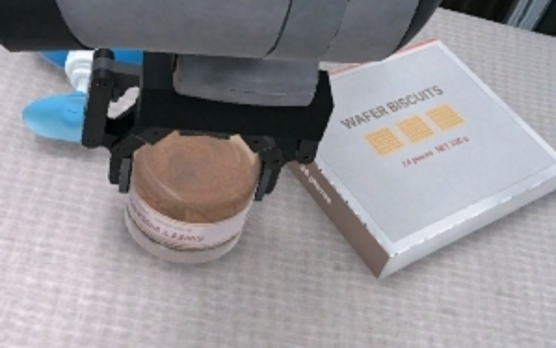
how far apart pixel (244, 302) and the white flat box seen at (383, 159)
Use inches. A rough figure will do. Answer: 6
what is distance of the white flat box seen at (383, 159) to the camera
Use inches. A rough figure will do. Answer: 24
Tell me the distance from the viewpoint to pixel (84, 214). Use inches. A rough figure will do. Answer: 22
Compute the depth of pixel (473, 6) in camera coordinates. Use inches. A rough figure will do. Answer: 44
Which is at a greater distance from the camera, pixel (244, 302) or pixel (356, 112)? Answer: pixel (356, 112)
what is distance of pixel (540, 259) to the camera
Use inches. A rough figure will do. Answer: 24
